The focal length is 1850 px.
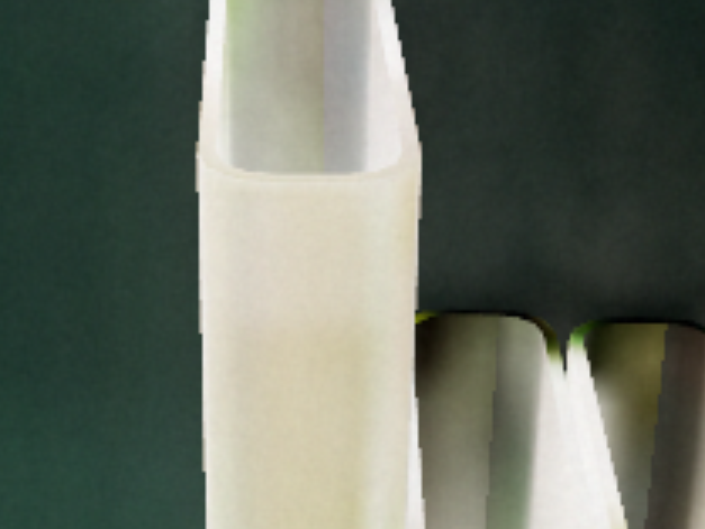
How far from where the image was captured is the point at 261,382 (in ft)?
0.33

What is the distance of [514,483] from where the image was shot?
5.86 inches

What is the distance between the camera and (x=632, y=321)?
0.14m

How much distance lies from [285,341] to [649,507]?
0.06 metres

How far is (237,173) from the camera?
3.75 inches

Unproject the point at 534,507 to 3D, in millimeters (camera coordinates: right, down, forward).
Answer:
(14, 19, 144)

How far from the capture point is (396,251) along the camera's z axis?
0.10 metres

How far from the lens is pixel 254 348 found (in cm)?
9.9

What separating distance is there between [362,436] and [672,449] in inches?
2.10

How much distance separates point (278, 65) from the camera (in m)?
0.13

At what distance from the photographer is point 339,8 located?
13.2 centimetres

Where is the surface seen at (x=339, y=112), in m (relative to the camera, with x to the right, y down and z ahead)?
(-0.001, -0.011, 0.135)

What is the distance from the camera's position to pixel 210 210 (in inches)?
3.82

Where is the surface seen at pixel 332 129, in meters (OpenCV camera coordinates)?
(-0.001, -0.010, 0.136)

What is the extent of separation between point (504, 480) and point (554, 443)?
0.02m
